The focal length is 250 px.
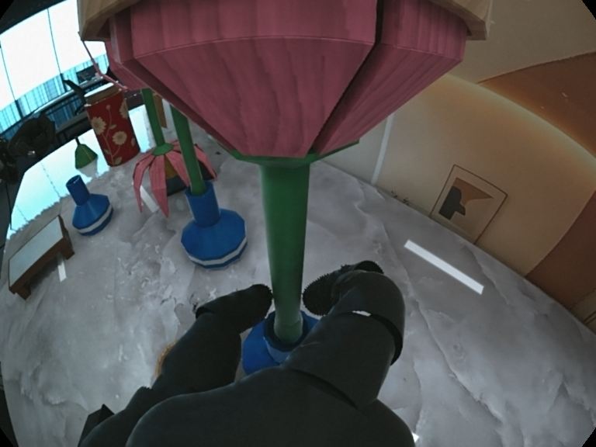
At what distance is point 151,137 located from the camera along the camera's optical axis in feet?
1.93

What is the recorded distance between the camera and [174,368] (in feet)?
0.21

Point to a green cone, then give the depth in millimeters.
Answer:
[85,159], 505 millimeters

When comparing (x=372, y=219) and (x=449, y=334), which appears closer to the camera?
(x=449, y=334)

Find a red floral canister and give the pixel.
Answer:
(116,147)

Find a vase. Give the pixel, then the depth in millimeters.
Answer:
(89, 207), 314 millimeters

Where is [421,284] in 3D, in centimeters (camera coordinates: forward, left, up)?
(27.7, -15.4, -7.6)

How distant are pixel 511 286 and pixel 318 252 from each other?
0.30 m

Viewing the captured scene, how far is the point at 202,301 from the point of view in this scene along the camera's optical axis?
0.26 metres

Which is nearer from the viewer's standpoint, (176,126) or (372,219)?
(176,126)

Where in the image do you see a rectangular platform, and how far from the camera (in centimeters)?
(21, 261), 23.0 centimeters

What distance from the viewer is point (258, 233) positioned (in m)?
0.34

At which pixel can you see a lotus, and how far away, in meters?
(162, 163), 0.286 meters

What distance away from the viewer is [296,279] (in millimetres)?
95

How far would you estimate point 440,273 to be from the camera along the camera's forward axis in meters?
0.29

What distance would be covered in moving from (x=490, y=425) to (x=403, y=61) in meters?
0.32

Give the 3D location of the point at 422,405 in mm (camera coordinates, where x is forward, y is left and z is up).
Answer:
(176, -122, -178)

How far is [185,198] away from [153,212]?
6.1cm

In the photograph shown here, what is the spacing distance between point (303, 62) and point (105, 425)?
0.299 feet

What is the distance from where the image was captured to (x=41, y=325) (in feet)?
0.66

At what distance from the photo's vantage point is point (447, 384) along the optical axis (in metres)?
0.19

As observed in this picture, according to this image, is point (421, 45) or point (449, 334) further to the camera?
point (449, 334)
